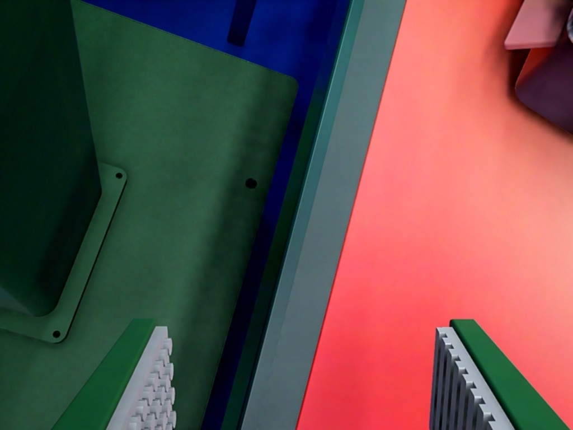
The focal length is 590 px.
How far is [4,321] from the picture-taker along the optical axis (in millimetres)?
529

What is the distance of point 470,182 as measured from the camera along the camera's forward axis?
0.659ft

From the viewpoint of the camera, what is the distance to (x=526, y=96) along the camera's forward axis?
8.08 inches

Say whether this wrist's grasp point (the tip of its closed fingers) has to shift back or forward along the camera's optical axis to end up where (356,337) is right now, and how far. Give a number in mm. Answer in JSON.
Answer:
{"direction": "forward", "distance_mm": 59}

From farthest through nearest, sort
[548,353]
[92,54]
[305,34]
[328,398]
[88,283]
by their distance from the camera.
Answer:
[305,34]
[92,54]
[88,283]
[548,353]
[328,398]

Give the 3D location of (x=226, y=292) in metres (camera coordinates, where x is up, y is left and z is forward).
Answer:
(-0.078, 0.060, 0.596)

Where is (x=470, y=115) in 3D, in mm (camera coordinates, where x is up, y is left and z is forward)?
(35, -66, 210)

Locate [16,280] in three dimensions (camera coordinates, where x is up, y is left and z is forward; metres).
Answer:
(-0.044, 0.183, 0.399)

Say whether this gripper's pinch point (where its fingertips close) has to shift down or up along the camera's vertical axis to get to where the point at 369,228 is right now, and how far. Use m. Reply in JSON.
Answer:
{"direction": "up", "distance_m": 0.027}

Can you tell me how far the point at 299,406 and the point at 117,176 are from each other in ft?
1.580

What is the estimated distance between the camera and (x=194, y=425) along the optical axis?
55.1 centimetres

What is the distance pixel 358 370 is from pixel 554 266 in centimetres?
7.9

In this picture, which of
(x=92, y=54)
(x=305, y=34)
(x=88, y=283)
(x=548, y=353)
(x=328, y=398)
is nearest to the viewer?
(x=328, y=398)

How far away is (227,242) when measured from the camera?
0.612 metres

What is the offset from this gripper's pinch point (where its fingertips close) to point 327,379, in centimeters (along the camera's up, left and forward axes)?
(-1.6, -0.8, 5.3)

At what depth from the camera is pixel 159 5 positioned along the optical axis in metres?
1.051

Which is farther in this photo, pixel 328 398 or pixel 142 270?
pixel 142 270

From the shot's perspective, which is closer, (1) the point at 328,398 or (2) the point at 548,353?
(1) the point at 328,398

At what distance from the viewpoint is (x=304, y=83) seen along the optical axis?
1.073m

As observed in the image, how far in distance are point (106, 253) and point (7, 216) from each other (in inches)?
10.26

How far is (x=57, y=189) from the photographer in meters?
0.410

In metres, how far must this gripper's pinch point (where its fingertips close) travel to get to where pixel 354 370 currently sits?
0.060

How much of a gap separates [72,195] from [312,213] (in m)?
0.328

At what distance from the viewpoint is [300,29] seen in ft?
3.633

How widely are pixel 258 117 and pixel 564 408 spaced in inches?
20.67

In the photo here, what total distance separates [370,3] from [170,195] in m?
0.430
